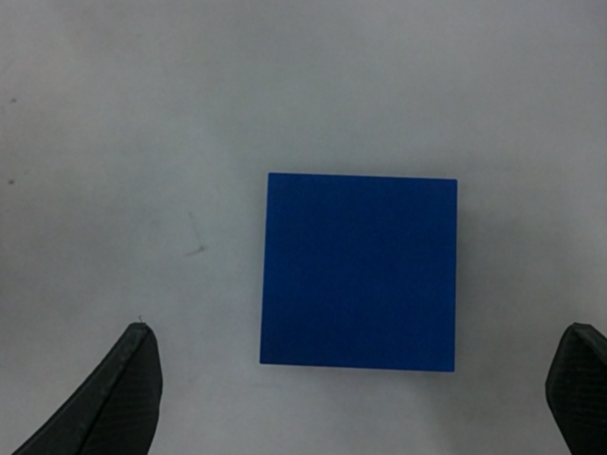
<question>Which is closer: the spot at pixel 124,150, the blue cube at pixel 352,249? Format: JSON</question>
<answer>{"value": "blue cube at pixel 352,249"}</answer>
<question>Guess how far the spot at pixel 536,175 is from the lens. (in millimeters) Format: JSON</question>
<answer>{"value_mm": 196}</answer>
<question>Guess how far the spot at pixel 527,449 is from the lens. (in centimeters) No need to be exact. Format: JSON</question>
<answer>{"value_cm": 19}</answer>
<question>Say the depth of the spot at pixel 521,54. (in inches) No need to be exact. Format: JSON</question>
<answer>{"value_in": 8}</answer>
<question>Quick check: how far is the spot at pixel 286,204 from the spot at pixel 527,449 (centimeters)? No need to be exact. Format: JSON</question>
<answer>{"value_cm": 12}</answer>
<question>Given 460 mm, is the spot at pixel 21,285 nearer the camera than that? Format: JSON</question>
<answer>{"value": true}</answer>
